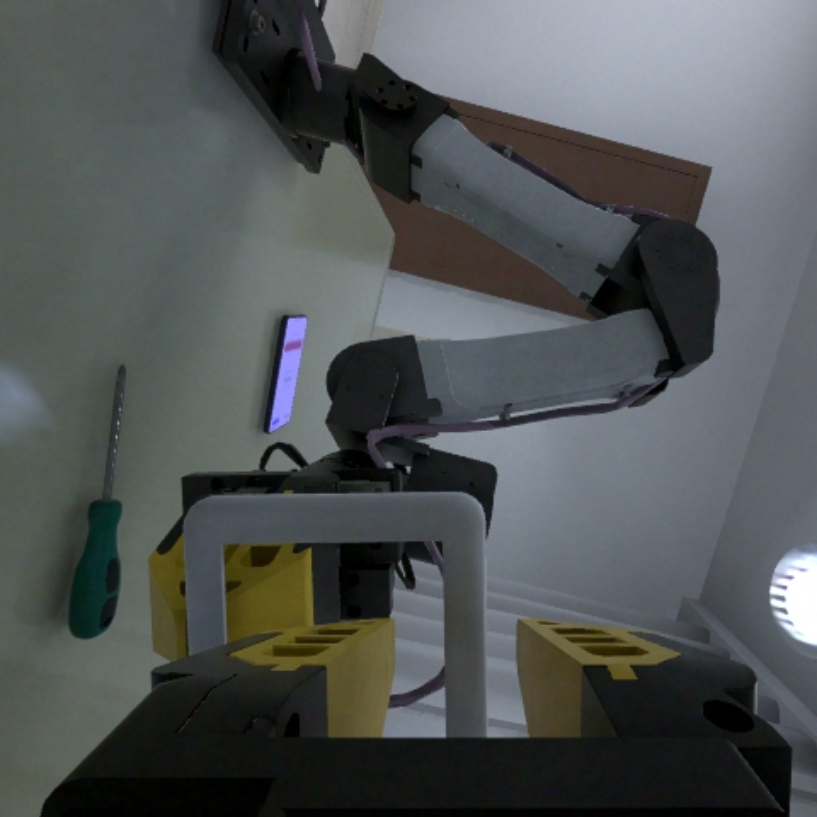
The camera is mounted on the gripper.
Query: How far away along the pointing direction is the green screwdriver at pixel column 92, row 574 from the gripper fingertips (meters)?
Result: 0.191 m
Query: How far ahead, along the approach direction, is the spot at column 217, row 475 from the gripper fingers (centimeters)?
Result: 8.3 cm
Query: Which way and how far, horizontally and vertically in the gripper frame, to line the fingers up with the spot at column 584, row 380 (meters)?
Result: right by 0.092 m, up by 0.073 m
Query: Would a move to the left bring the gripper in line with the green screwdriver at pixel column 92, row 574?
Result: yes
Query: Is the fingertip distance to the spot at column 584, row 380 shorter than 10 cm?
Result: no
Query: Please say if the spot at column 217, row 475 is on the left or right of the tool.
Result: left
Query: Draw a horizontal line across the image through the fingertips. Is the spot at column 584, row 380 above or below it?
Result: above
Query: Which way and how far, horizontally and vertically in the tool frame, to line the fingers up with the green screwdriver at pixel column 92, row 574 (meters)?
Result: left by 0.254 m, down by 0.062 m
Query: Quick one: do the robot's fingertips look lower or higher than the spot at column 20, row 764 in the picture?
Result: higher
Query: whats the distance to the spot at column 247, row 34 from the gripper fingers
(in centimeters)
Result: 42.9 cm
